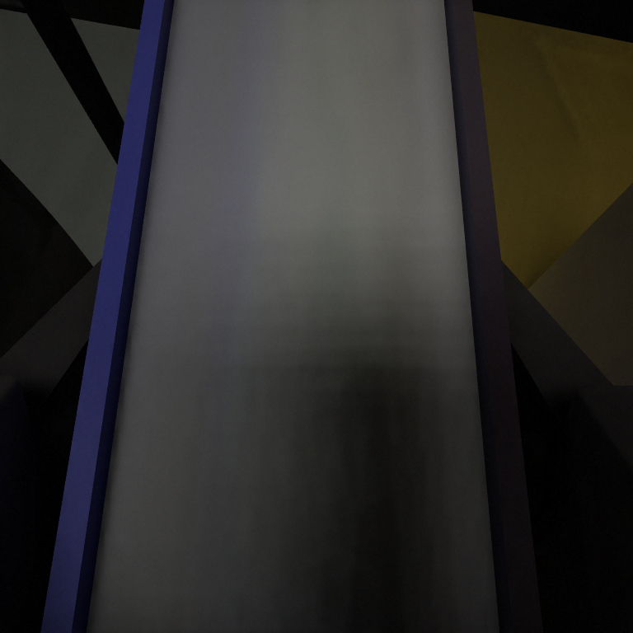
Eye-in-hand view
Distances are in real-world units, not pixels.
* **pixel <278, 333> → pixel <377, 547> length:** 2 cm
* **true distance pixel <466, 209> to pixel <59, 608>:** 4 cm
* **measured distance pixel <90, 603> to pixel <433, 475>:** 3 cm
